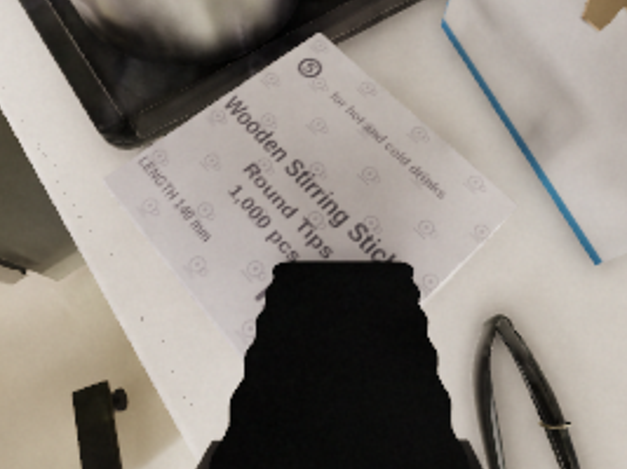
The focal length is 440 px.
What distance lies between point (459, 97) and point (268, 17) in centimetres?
14.3

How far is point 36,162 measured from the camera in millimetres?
300

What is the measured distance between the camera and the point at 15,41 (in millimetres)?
333

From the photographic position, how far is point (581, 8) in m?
0.200

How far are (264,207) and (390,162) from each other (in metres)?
0.066

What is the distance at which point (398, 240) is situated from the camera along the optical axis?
203mm

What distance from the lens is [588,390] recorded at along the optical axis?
0.791 feet

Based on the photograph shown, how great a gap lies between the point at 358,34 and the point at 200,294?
233 mm

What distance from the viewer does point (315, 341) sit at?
0.127 meters

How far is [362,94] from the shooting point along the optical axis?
231 mm

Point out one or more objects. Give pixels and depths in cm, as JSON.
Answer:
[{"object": "foam block", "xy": [329, 449], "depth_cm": 9.5}, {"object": "white printed packet", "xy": [315, 174], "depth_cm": 21.6}]

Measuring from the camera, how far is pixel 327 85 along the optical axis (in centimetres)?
23.3

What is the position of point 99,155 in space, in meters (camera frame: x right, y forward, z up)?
(-0.136, 0.300, 0.054)

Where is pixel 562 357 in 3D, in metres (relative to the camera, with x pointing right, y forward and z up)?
(0.144, 0.247, -0.068)
